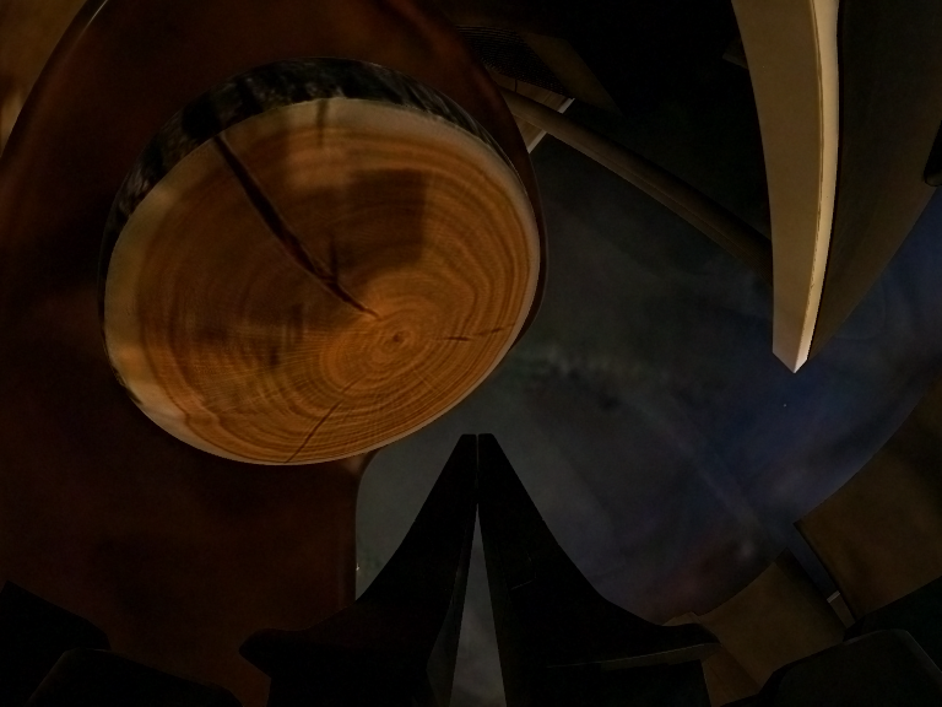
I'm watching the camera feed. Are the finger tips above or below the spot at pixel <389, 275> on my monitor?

In the camera image, the finger tips are below the spot at pixel <389, 275>.

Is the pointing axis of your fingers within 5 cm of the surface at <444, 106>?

nope

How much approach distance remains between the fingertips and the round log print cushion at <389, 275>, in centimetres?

Approx. 19.8 cm.

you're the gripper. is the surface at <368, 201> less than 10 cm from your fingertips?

nope

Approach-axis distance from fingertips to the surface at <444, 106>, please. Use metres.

0.216 m in the pointing direction.

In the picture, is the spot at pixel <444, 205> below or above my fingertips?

The spot at pixel <444, 205> appears above the fingertips in the picture.

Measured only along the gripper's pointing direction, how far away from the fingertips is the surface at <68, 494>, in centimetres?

That'd be 5.4 cm.

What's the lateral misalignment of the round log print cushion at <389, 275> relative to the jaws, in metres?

That's 0.058 m to the left.

